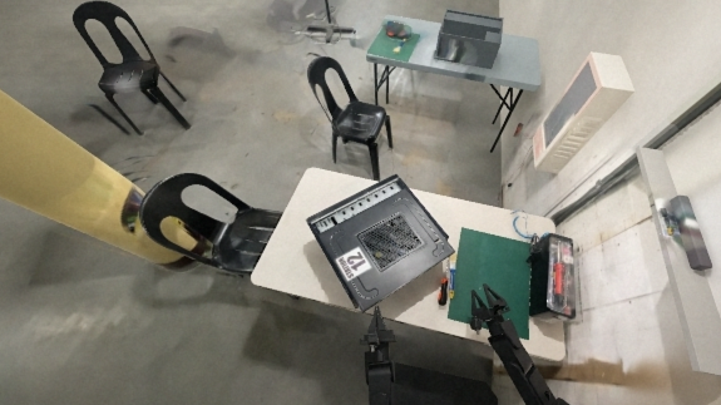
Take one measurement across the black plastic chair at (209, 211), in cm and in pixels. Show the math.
True size ~ 38.1 cm
Endpoints: (189, 256), (221, 186)
Apparent size = sqrt((221 - 189)**2 + (256 - 186)**2) = 77 px
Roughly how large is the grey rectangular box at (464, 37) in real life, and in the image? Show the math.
True size ~ 39.3 cm
Endpoints: (439, 33), (500, 44)
Apparent size = sqrt((500 - 439)**2 + (44 - 33)**2) = 62 px
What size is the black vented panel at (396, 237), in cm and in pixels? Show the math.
True size ~ 38.5 cm
Endpoints: (339, 274), (428, 217)
Apparent size = sqrt((428 - 339)**2 + (274 - 217)**2) = 106 px
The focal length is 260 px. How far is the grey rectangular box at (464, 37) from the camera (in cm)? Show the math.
Depth = focal length * true size / apparent size = 260 * 39.3 / 62 = 164.8 cm
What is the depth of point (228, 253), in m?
1.40
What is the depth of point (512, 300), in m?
1.02
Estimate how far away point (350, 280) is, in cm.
85.9
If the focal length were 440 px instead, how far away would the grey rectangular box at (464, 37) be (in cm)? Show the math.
Depth = focal length * true size / apparent size = 440 * 39.3 / 62 = 278.9 cm
